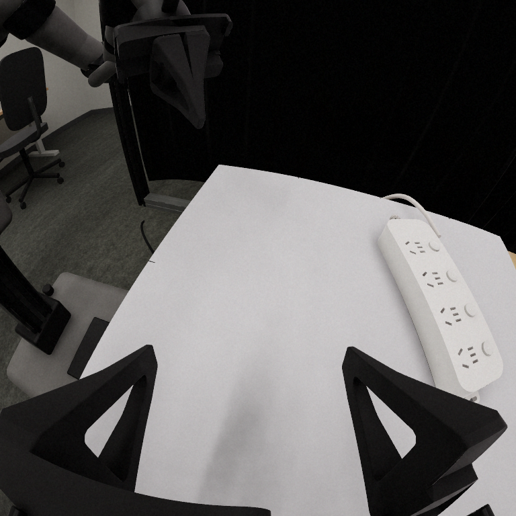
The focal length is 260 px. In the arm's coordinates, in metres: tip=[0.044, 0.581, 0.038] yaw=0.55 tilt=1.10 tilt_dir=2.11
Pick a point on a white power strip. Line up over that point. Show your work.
White power strip: at (471, 363)
Where the gripper would land: (249, 394)
Gap right in the picture ≈ 0.184 m
Gap up in the picture ≈ -0.008 m (measured parallel to the ground, though from here the point appears above the landing spot)
Picture right, in the arm's axes = (cos(yaw), sin(yaw)) = (cos(0.55), sin(0.55)) = (0.853, 0.523)
Picture up, in the arm's axes = (-sin(yaw), cos(yaw)) = (-0.523, 0.853)
Move = gap right * picture right + gap up * picture up = 0.184 * (0.853, 0.523) + (-0.008) * (-0.523, 0.853) = (0.161, 0.089) m
Goal = tip + move = (0.044, 0.581) + (0.161, 0.089) = (0.205, 0.670) m
Distance to move = sqrt(0.161^2 + 0.089^2) = 0.184 m
Lined up already (within 0.02 m)? 0.184 >= 0.02, so no
